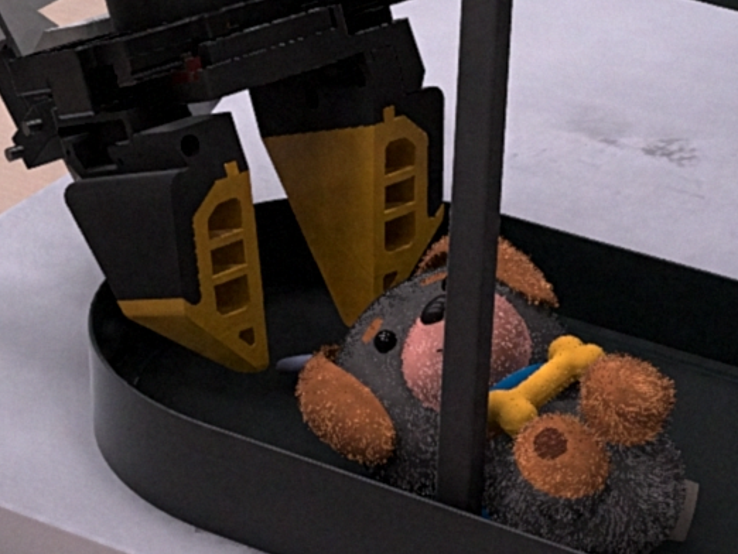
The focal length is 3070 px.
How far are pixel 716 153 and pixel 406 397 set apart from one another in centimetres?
26.2

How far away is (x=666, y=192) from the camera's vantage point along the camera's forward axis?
987mm

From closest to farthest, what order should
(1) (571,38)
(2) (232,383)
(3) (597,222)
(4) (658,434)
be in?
(4) (658,434) → (2) (232,383) → (3) (597,222) → (1) (571,38)

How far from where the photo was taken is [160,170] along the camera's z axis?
2.687 feet

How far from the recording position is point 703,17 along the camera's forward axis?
43.81 inches

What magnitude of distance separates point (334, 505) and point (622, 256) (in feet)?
0.494

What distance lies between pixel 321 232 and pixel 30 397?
0.095 meters

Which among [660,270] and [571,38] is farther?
[571,38]

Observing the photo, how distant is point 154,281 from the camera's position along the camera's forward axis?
0.827m

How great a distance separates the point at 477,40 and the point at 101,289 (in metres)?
0.189

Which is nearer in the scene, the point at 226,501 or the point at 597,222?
the point at 226,501

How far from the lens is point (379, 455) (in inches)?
30.98

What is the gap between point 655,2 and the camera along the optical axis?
1.126 meters

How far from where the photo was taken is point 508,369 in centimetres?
78.3

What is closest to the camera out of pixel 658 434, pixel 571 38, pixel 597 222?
pixel 658 434

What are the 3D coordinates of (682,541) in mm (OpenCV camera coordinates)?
(82, 69, 799)

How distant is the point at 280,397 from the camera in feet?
2.840

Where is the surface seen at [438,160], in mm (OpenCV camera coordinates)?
(20, -33, 860)

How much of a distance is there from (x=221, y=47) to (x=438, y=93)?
7.2cm

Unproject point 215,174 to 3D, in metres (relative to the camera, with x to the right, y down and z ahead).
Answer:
(-0.041, -0.027, 0.812)

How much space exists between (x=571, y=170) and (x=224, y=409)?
192 mm

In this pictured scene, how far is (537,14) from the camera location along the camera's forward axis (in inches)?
43.91

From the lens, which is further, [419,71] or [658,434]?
[419,71]
